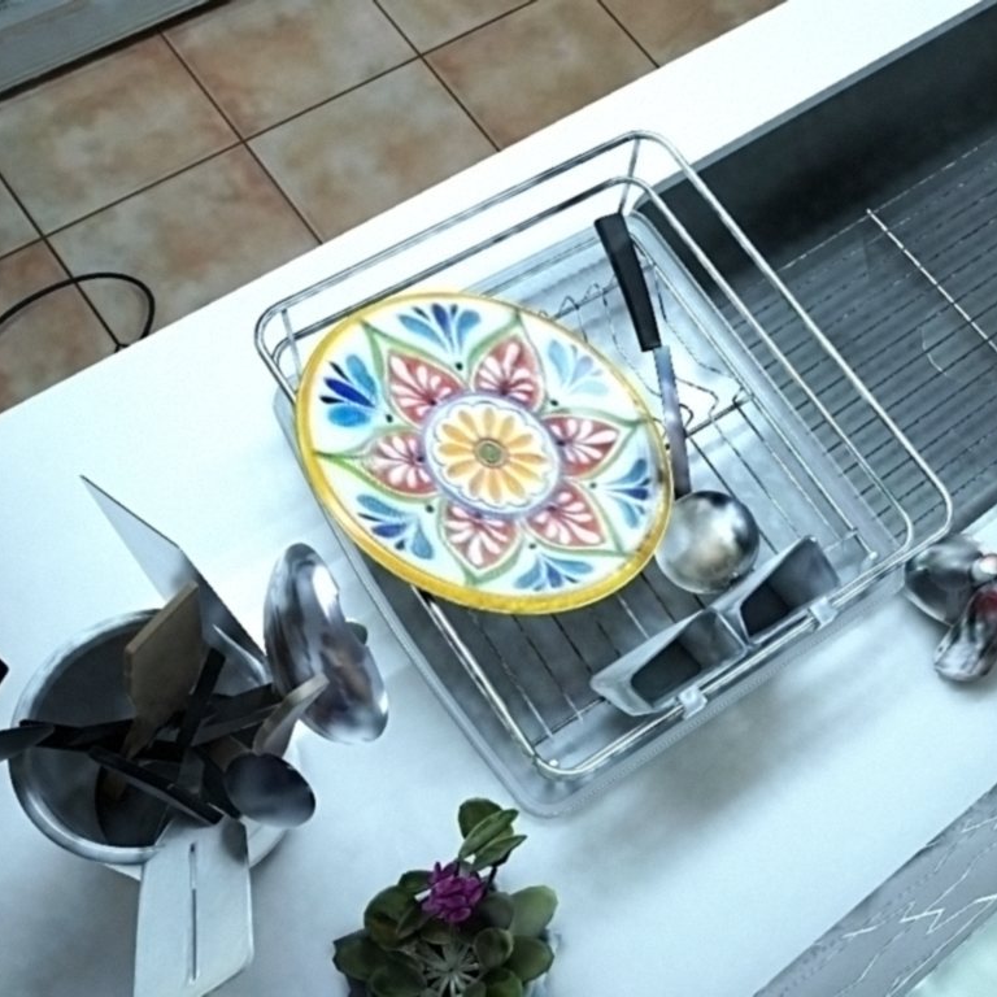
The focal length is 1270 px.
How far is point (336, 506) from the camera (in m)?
0.777
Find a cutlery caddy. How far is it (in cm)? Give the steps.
Location: (747, 604)
Edge pixels: (622, 709), (833, 567)
Apparent size = sqrt((833 - 622)^2 + (709 - 567)^2) = 254 px
Actual size ≈ 16.5 cm
Distance = focal length * actual size / apparent size = 1270 * 16.5 / 254 = 82.5 cm
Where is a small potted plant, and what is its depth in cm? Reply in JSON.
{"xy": [445, 939], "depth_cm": 71.5}
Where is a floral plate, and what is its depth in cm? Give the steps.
Location: (436, 416)
Edge pixels: (306, 365), (660, 542)
Apparent size = sqrt((660 - 306)^2 + (542 - 365)^2) = 396 px
Actual size ≈ 26.2 cm
Distance = focal length * actual size / apparent size = 1270 * 26.2 / 396 = 84.0 cm
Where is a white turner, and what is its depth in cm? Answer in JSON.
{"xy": [234, 928], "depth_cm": 57.2}
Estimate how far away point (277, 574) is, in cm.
60.9
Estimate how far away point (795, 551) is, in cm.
84.2
